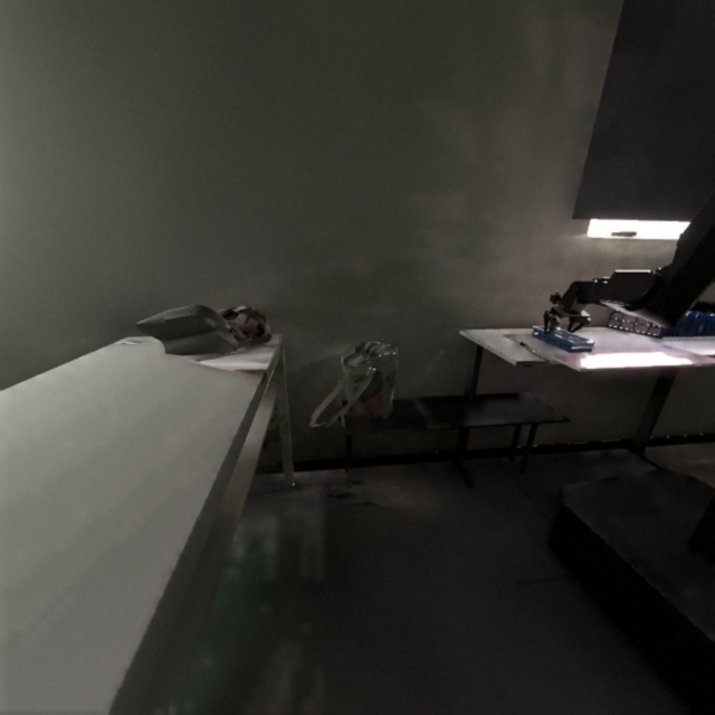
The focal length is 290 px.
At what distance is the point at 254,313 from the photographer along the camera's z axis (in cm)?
108.7

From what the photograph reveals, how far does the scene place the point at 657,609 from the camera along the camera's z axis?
0.72m

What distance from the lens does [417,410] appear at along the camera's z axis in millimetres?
1245

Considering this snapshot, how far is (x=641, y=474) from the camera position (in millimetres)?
1108

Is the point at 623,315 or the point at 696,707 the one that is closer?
the point at 696,707

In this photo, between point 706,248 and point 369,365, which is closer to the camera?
point 706,248

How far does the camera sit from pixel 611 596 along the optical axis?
835 mm

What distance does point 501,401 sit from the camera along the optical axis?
1.33m

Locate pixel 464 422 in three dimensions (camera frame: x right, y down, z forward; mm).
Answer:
(431, 264, 1157)

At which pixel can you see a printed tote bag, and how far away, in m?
(363,394), 1.159 m

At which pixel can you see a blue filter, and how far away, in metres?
(558, 337), 1.005 metres

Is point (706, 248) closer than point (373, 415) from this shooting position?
Yes

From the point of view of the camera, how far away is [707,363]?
0.87 meters

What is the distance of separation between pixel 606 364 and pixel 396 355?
67.0cm

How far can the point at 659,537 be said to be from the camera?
856mm

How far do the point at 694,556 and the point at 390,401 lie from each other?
0.98 m

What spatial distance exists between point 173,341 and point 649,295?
1.25m

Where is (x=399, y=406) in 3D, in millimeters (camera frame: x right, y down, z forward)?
(187, 217, 1280)

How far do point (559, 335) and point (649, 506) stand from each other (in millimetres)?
639
